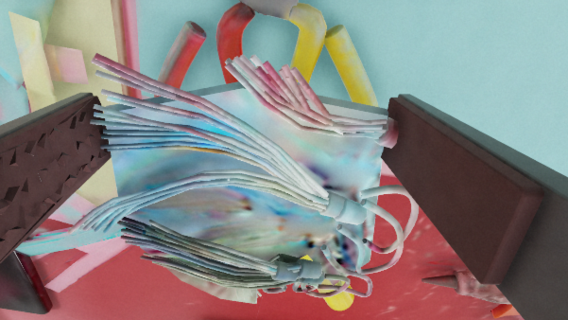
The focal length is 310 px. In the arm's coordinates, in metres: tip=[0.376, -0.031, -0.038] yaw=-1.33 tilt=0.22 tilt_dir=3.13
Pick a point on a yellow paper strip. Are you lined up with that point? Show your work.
Yellow paper strip: at (23, 30)
Spot straight below the gripper: (260, 58)
Error right in the picture ≈ -0.097 m
Error up in the picture ≈ 0.012 m
Picture right, in the arm's axes = (cos(yaw), sin(yaw)) = (cos(-1.33), sin(-1.33)) = (0.238, -0.971)
Picture up, in the arm's axes = (-sin(yaw), cos(yaw)) = (0.971, 0.238)
Move = error right * picture right + error up * picture up = -0.097 * (0.238, -0.971) + 0.012 * (0.971, 0.238) = (-0.011, 0.097) m
Goal = tip + move = (0.376, -0.031) + (-0.011, 0.097) = (0.365, 0.066) m
Distance to move = sqrt((-0.011)^2 + 0.097^2) = 0.098 m
Lined up (within 0.02 m)? 0.098 >= 0.02, so no
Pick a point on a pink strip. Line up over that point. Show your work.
Pink strip: at (129, 13)
Spot straight below the gripper: (260, 58)
Error right in the picture ≈ -0.057 m
Error up in the picture ≈ 0.017 m
Picture right, in the arm's axes = (cos(yaw), sin(yaw)) = (cos(-1.33), sin(-1.33)) = (0.238, -0.971)
Picture up, in the arm's axes = (-sin(yaw), cos(yaw)) = (0.971, 0.238)
Move = error right * picture right + error up * picture up = -0.057 * (0.238, -0.971) + 0.017 * (0.971, 0.238) = (0.003, 0.059) m
Goal = tip + move = (0.376, -0.031) + (0.003, 0.059) = (0.379, 0.028) m
Distance to move = sqrt(0.003^2 + 0.059^2) = 0.059 m
Lined up to begin with (within 0.02 m)? 0.059 >= 0.02, so no
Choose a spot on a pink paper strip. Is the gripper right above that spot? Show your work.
Pink paper strip: at (102, 251)
Spot straight below the gripper: (260, 58)
Error right in the picture ≈ -0.129 m
Error up in the picture ≈ -0.159 m
Picture right, in the arm's axes = (cos(yaw), sin(yaw)) = (cos(-1.33), sin(-1.33)) = (0.238, -0.971)
Picture up, in the arm's axes = (-sin(yaw), cos(yaw)) = (0.971, 0.238)
Move = error right * picture right + error up * picture up = -0.129 * (0.238, -0.971) + (-0.159) * (0.971, 0.238) = (-0.185, 0.087) m
Goal = tip + move = (0.376, -0.031) + (-0.185, 0.087) = (0.191, 0.056) m
Distance to move = sqrt((-0.185)^2 + 0.087^2) = 0.204 m
Lined up (within 0.02 m)? 0.204 >= 0.02, so no
